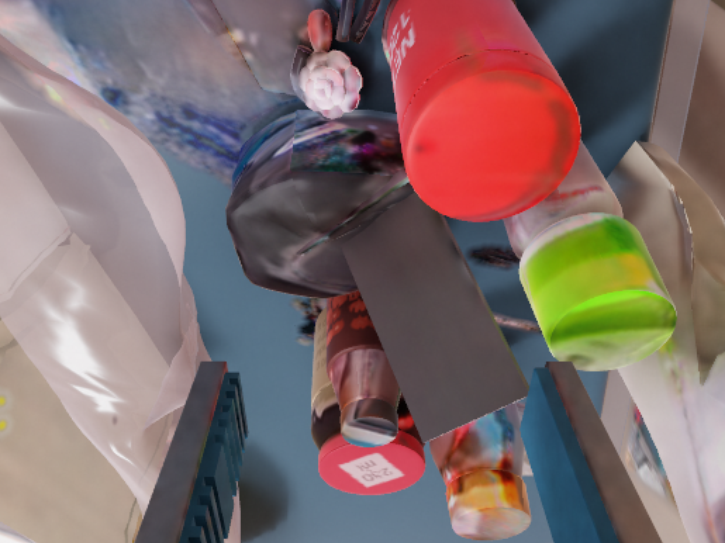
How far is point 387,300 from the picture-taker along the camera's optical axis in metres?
0.215

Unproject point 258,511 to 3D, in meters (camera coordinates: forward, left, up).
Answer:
(0.491, 0.089, -0.206)

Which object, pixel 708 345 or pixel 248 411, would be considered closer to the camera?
pixel 708 345

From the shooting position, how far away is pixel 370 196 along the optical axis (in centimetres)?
21.5

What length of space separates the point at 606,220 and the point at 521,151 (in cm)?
4.5

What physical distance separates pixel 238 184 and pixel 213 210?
0.193ft

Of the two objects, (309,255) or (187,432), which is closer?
(187,432)

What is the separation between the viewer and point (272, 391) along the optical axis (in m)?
0.376

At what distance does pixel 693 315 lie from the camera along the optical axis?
8.00 inches

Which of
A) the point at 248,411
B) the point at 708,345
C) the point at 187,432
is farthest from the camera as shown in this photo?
the point at 248,411

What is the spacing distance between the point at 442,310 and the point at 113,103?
0.524ft

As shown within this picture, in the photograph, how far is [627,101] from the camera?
24.4cm

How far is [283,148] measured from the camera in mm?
224

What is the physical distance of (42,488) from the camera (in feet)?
0.798

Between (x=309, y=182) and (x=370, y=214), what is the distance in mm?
27

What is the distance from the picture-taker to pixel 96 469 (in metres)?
0.275

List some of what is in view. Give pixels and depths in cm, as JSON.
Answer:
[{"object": "white flower charm", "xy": [320, 92], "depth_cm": 21.4}, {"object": "black pouch", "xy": [373, 238], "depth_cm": 22.1}]

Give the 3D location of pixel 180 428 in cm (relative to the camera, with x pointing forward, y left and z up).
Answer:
(11.4, 3.6, -3.1)
